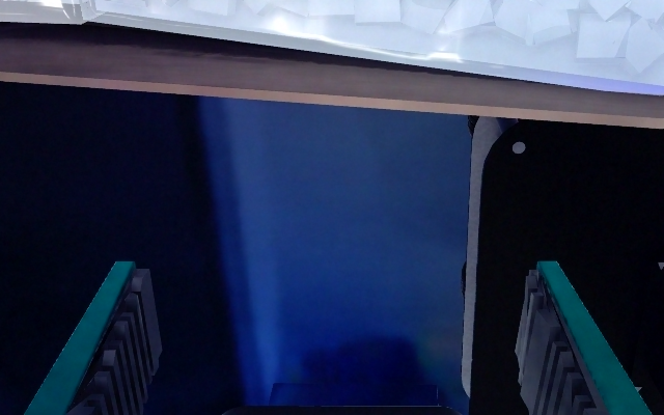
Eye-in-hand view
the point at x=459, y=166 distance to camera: 1.066m
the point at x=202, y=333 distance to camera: 1.263m
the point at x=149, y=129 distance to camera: 1.086m
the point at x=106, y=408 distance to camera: 0.114m
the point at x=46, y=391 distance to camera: 0.110m
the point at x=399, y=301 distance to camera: 1.191m
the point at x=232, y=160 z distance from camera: 1.097m
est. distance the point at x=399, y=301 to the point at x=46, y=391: 1.102m
